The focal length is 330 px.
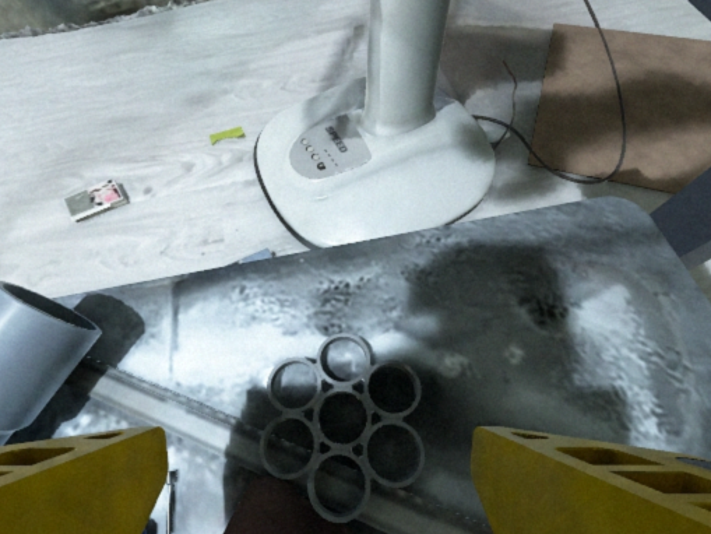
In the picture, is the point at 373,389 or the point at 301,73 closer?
the point at 373,389

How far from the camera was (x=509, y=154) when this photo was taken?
0.565 meters

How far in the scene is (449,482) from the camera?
0.117 m

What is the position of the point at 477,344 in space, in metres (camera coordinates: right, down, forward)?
(0.050, 0.033, 0.142)

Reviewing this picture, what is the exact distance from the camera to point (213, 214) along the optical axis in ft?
1.695

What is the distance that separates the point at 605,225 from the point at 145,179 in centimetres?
62.5

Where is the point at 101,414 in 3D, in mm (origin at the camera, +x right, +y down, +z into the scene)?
(-107, 62, 127)

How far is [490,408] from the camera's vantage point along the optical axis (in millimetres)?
130

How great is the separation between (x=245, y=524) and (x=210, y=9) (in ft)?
3.299

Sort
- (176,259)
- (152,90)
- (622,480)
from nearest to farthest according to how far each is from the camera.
1. (622,480)
2. (176,259)
3. (152,90)

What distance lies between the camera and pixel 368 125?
49.9cm

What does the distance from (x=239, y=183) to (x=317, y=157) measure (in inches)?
5.86

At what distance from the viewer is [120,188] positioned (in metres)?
0.545

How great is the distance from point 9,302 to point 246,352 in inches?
3.28

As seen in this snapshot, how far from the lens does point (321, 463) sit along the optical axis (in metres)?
0.117

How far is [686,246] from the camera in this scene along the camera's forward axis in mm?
272
